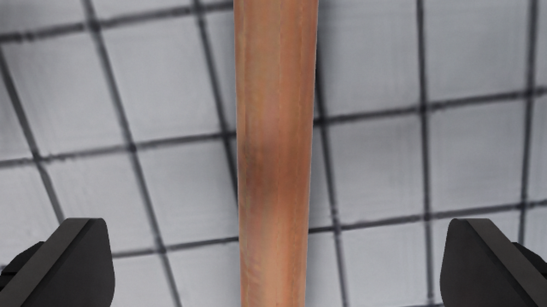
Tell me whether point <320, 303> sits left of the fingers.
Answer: No.
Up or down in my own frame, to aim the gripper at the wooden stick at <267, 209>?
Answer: Down.
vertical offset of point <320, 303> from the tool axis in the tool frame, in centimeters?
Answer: 8.2 centimeters down.
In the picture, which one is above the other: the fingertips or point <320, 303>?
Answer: The fingertips.
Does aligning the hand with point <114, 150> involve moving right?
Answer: No.
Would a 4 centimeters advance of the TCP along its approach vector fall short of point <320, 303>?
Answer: Yes.
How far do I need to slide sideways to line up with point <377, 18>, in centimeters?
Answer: 3.6 centimeters right.
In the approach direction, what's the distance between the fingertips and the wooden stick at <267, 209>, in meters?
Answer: Approx. 0.051 meters.
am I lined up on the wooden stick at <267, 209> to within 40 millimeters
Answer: Yes.
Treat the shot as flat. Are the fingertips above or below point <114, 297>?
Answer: Above.
